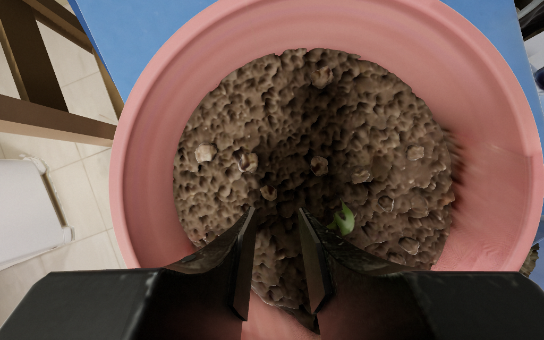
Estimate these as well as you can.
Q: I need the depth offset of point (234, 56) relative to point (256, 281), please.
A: Something like -1.7 inches.
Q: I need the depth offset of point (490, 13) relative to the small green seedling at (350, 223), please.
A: Something like 2.3 inches.
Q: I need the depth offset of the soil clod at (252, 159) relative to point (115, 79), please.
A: Something like -3.3 inches.
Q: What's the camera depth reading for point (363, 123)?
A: The depth is 7.0 inches.
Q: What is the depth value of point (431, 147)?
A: Looks like 7.0 inches.
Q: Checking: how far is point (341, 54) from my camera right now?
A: Somewhere near 6.8 inches.
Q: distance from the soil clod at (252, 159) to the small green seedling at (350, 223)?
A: 4.4 inches or so.
